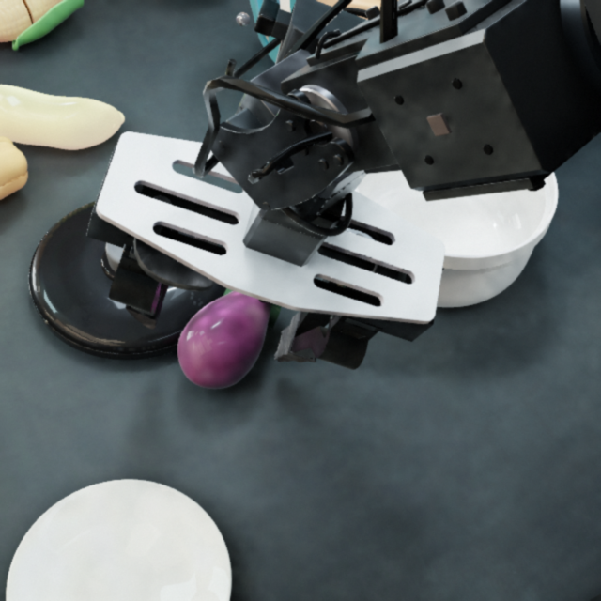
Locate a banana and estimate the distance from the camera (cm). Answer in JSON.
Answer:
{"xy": [69, 115], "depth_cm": 57.6}

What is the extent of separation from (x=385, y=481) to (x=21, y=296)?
0.23 meters

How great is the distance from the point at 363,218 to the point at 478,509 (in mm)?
163

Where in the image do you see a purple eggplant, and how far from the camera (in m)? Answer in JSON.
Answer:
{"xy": [227, 352], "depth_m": 0.480}

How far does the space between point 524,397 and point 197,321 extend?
0.18 m

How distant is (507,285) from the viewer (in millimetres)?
543

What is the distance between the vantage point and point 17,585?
0.42 metres

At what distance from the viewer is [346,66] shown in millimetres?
267

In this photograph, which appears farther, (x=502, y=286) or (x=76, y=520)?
(x=502, y=286)

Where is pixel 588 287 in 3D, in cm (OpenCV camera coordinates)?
(16.9, -0.7, 56.4)

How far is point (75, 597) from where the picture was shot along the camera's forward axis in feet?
1.42

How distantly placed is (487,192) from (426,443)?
0.958 ft

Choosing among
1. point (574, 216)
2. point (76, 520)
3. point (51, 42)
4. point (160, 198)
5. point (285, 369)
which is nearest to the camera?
point (160, 198)

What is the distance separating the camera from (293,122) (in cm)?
29.2

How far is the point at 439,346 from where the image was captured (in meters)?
0.53

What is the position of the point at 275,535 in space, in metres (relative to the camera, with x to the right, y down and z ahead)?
(-0.012, 0.113, 0.461)

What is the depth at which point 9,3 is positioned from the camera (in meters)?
0.63

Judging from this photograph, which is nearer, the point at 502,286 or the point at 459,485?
the point at 459,485

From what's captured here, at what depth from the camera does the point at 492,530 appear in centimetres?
47.0
